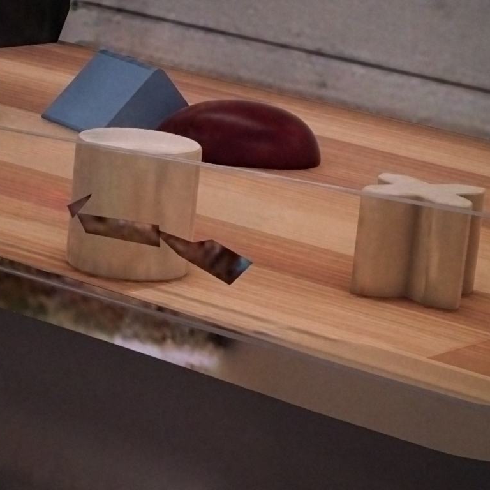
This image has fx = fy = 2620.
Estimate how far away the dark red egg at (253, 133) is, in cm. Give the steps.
Physical size ≈ 4.5 cm
Edges: (157, 126), (317, 139)
Apparent size = sqrt((317 - 157)^2 + (139 - 126)^2) = 161 px
Depth = focal length * physical size / apparent size = 2620 * 4.5 / 161 = 73.2 cm
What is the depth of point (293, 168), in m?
0.731
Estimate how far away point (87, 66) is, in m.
0.771
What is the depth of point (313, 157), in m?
0.736
